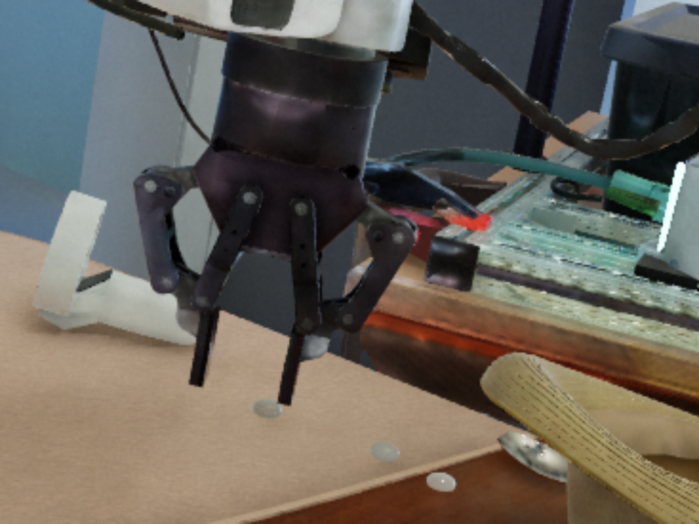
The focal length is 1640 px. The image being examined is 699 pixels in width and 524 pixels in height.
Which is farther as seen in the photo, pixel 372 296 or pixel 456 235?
pixel 456 235

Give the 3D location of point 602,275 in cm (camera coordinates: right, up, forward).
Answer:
(19.2, -1.0, 124.4)

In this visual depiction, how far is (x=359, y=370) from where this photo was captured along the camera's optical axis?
127.0 centimetres

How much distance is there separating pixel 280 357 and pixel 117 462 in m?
0.275

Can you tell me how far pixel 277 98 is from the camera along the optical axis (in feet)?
2.444

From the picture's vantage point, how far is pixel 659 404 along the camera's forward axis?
3.295ft

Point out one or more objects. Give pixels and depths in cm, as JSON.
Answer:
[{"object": "white vr controller", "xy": [80, 298], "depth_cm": 121.5}, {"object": "tan hat", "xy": [669, 509], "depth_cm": 77.9}]

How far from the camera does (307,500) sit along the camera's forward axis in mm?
1006

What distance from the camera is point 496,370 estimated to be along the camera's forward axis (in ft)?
2.951

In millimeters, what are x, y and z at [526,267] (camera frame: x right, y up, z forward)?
(136, -4, 1259)

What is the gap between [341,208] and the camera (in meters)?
0.781

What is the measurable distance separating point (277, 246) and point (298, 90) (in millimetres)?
85

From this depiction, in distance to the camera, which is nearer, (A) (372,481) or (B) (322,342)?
(B) (322,342)

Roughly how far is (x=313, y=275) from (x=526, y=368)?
0.161m

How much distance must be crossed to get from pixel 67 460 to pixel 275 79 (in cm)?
35.7

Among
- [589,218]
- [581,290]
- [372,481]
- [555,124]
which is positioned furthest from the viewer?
[589,218]

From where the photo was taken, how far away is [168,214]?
2.640ft

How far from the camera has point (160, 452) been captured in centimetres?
104.0
